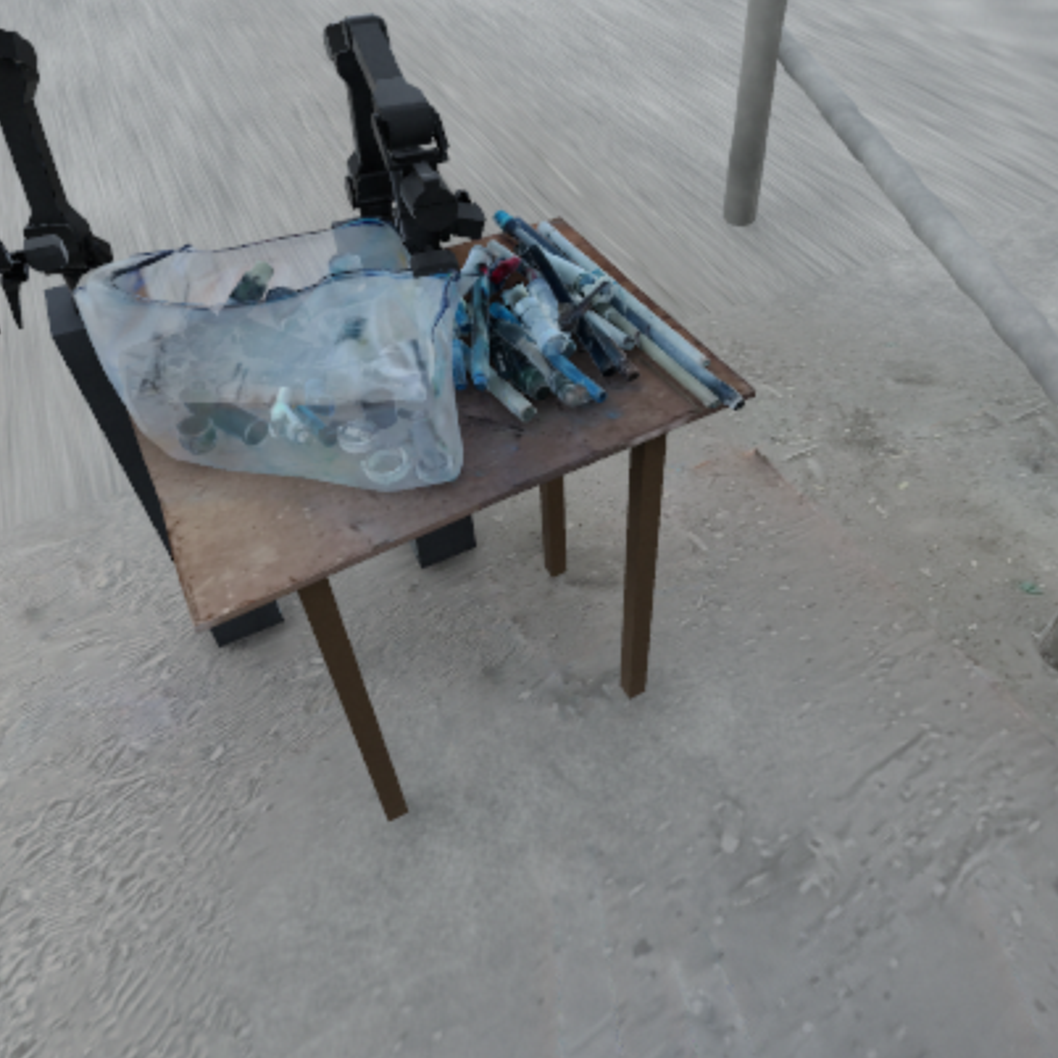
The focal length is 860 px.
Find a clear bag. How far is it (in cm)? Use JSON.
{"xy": [296, 361], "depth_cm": 103.1}
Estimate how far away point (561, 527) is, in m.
1.935
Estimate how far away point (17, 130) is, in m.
1.171
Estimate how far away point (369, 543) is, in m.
1.023
